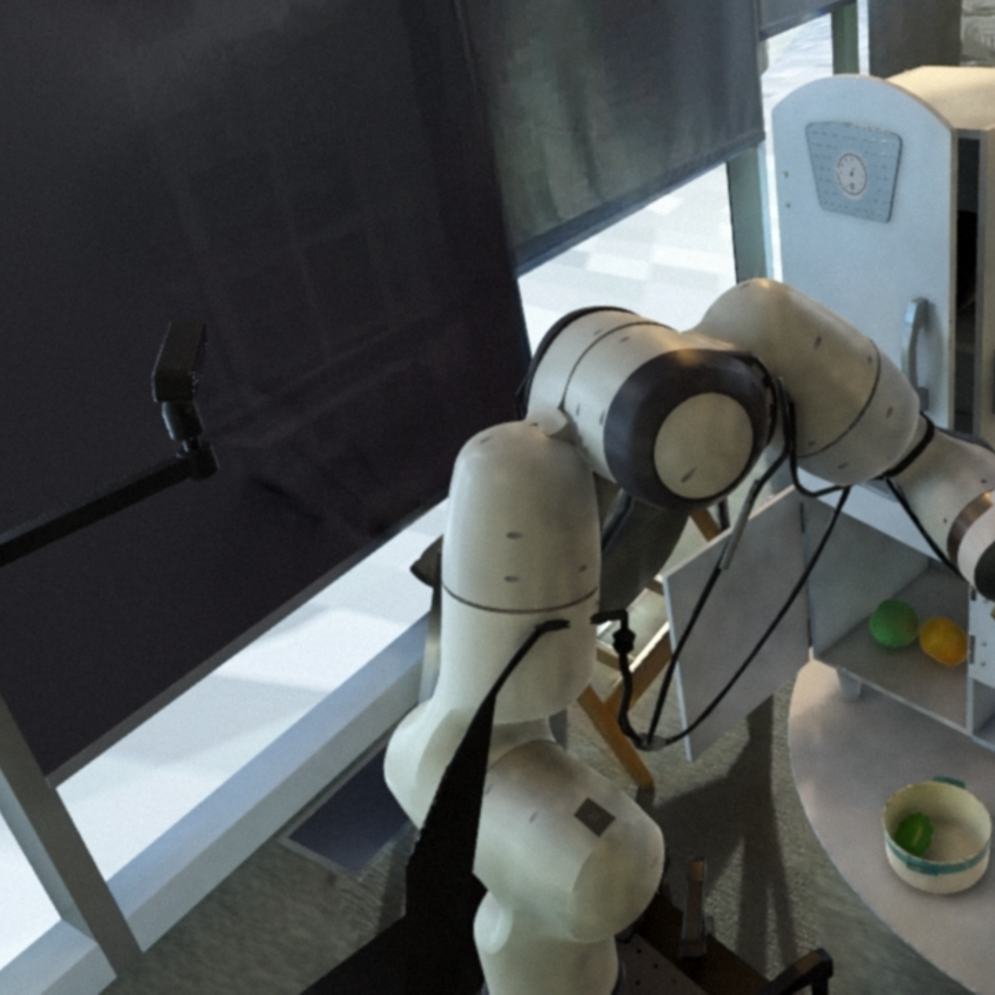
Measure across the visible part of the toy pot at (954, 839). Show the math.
True size ≈ 13.4 cm
Edges: (931, 781), (947, 892)
Size in the image = sqrt((947 - 931)^2 + (892 - 781)^2) = 112 px
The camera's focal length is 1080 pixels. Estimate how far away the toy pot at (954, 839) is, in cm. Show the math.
Depth = focal length * true size / size in the image = 1080 * 13.4 / 112 = 129.2 cm
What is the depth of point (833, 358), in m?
0.747
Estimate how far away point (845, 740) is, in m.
1.493
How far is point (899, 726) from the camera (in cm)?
150.3
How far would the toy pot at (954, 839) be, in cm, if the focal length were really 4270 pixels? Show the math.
Depth = focal length * true size / size in the image = 4270 * 13.4 / 112 = 510.9 cm
